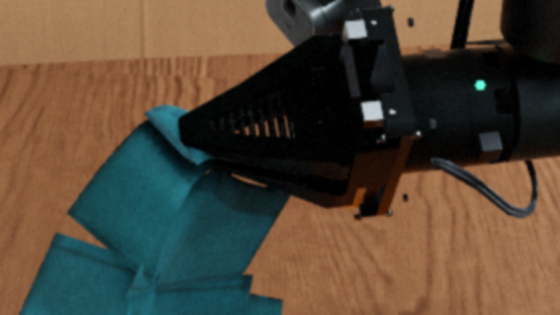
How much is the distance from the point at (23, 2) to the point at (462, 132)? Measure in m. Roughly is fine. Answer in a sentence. Taking depth into account, the point at (23, 2) and the point at (462, 132) are 1.0 metres apart.
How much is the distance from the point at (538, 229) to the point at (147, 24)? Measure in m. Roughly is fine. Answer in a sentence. Taking depth into account, the point at (538, 229) and the point at (147, 24) are 0.5 metres apart.
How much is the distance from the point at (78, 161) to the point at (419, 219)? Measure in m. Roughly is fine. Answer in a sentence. Taking depth into account, the point at (78, 161) and the point at (419, 219) are 0.4 metres apart.
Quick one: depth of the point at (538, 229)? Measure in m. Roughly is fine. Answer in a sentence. Relative to the camera, the point at (538, 229) sits at a depth of 1.3 metres.
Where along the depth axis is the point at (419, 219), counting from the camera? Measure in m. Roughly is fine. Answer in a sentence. The point at (419, 219) lies at roughly 1.3 metres from the camera.
